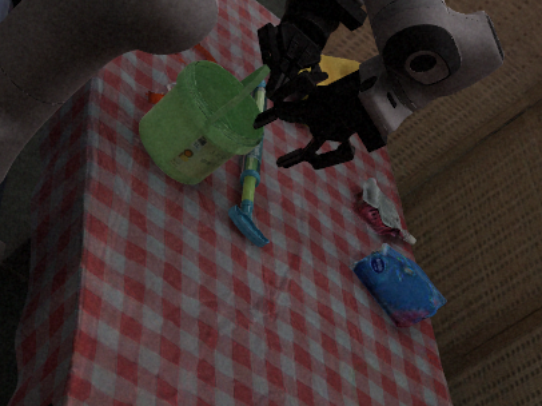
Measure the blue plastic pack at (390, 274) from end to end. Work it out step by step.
True size ≈ 12.6 cm
Edges: (372, 251), (425, 318)
Size in pixels = √((425 − 372)² + (318 − 251)²) = 85 px
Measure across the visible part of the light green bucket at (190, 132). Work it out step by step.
True size ≈ 19.4 cm
Edges: (149, 154), (265, 77)
Size in pixels = √((265 − 149)² + (154 − 77)²) = 139 px
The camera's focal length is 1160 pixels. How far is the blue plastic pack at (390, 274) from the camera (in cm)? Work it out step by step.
Distance from the camera = focal length × true size / size in pixels = 1160 × 12.6 / 85 = 172.0 cm
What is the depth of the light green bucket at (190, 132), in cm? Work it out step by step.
Distance from the camera = focal length × true size / size in pixels = 1160 × 19.4 / 139 = 161.9 cm
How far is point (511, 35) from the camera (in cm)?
234.8
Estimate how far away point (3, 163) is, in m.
1.280
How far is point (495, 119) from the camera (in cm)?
244.6
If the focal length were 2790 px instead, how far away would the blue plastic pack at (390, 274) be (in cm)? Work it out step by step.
Distance from the camera = focal length × true size / size in pixels = 2790 × 12.6 / 85 = 413.6 cm
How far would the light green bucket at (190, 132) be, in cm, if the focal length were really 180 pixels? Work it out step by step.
Distance from the camera = focal length × true size / size in pixels = 180 × 19.4 / 139 = 25.1 cm
